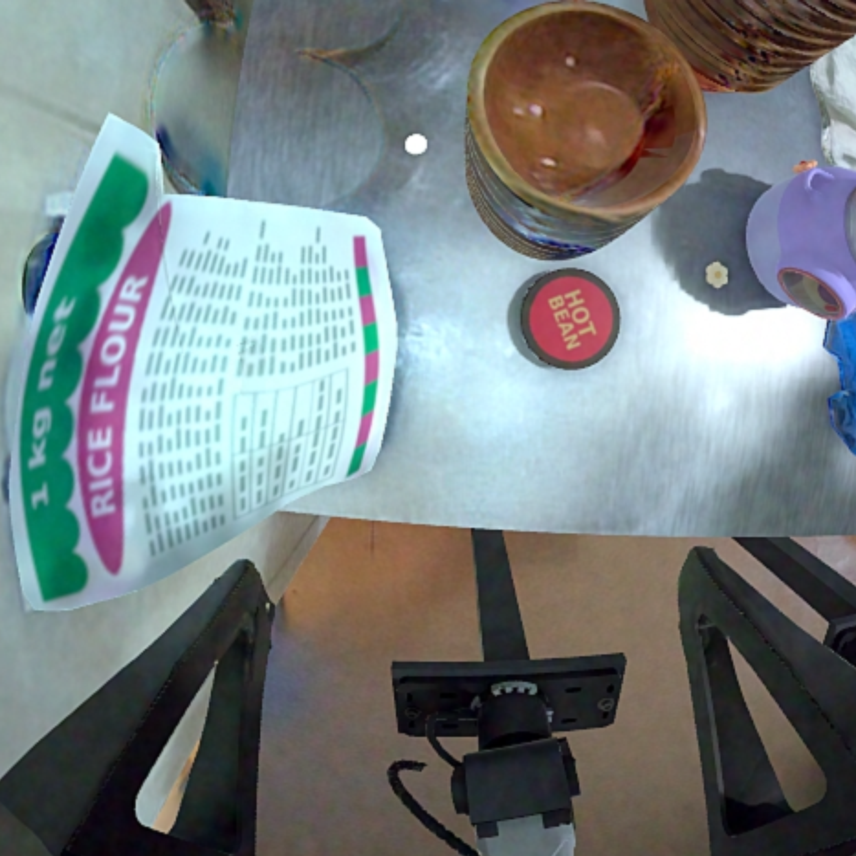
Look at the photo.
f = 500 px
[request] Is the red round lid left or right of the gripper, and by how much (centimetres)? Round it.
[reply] 6 to the right
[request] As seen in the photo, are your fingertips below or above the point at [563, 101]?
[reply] below
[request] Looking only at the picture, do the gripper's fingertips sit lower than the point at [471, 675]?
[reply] no
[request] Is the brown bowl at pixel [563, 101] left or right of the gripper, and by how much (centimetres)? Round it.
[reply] 5 to the right
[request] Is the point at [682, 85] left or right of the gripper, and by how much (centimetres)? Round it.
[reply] 11 to the right
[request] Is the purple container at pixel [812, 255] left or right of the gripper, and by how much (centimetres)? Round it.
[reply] 22 to the right
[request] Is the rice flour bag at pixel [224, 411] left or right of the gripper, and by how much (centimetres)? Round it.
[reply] 11 to the left
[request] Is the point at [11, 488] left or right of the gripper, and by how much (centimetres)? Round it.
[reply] 16 to the left
